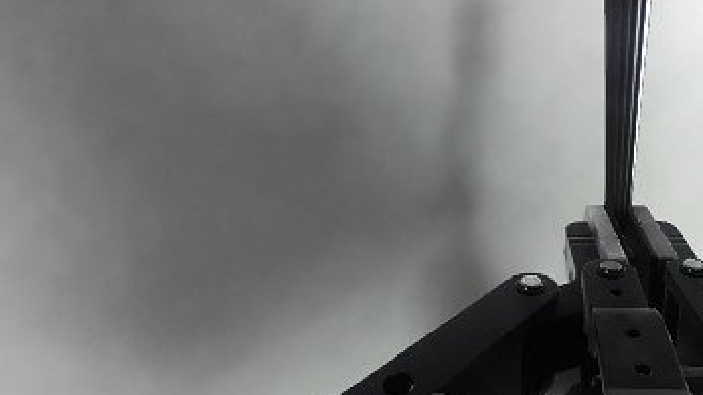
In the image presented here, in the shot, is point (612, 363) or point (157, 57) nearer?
point (612, 363)

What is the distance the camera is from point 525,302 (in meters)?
0.106

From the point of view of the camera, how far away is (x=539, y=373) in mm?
112

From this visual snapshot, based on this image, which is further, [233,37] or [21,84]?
[21,84]

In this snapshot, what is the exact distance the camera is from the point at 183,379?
0.355m

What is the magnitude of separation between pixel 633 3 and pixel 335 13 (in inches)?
5.73

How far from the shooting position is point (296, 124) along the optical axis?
0.276 metres

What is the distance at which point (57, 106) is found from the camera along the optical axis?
0.311 meters

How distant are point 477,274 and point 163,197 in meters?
0.164

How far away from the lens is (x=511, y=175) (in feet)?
0.822

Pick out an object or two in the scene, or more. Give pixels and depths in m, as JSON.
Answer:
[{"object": "silver cutlery", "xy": [625, 53], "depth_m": 0.137}]

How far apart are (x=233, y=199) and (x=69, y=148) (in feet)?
0.273

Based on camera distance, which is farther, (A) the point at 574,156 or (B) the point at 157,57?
(B) the point at 157,57

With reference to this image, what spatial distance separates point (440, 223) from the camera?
271mm

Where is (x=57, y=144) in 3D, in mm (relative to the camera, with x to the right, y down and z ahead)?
(-134, -28, 319)

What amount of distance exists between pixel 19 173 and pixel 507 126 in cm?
24.8

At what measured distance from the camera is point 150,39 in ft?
0.926

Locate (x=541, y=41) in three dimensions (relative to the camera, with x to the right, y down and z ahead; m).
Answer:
(0.085, -0.069, 0.224)
